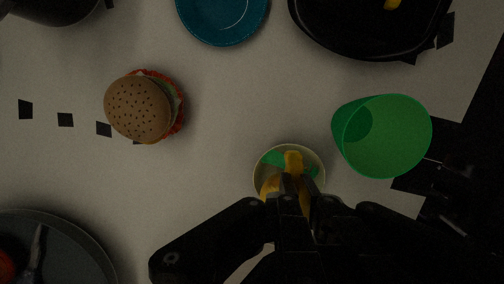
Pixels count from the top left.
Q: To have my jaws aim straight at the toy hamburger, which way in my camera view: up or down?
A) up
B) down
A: A)
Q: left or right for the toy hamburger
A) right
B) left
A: B)
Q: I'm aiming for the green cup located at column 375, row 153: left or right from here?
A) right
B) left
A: A)
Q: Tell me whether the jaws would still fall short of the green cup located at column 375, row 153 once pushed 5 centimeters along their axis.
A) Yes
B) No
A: A)
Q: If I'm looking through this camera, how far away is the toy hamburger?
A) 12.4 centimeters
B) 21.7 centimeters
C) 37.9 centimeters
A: B)
